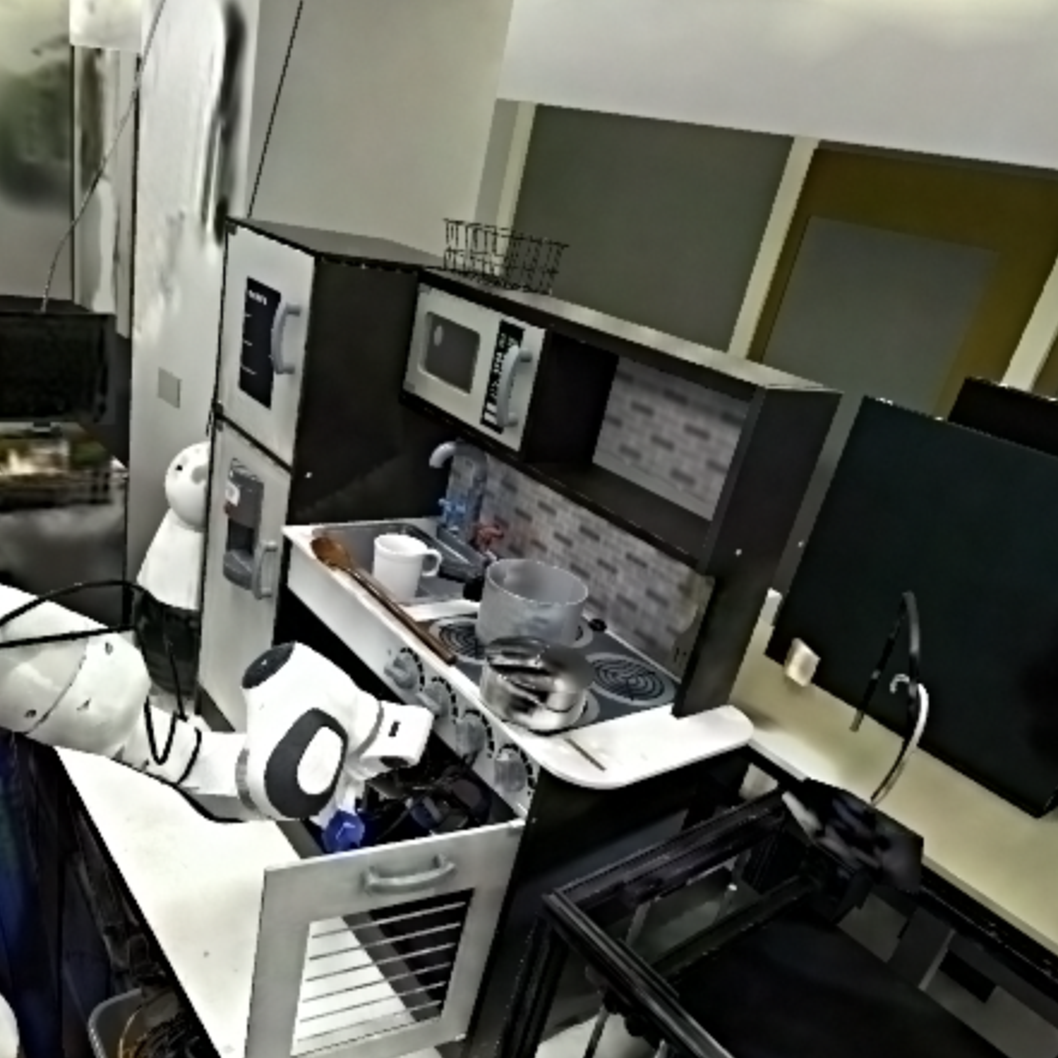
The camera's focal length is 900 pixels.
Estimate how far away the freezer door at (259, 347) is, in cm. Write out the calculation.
Actual size: about 28.1 cm
Edges: (249, 434), (273, 240)
Size in pixels = sqrt((273 - 249)^2 + (434 - 240)^2) = 195 px
Depth = focal length * actual size / size in pixels = 900 * 28.1 / 195 = 129.7 cm
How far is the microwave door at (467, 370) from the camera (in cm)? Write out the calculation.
Actual size: about 15.0 cm
Edges: (451, 414), (490, 309)
Size in pixels = sqrt((490 - 451)^2 + (414 - 309)^2) = 112 px
Depth = focal length * actual size / size in pixels = 900 * 15.0 / 112 = 120.5 cm
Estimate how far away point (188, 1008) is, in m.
1.173
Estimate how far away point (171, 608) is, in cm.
164.5
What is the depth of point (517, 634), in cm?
103.9
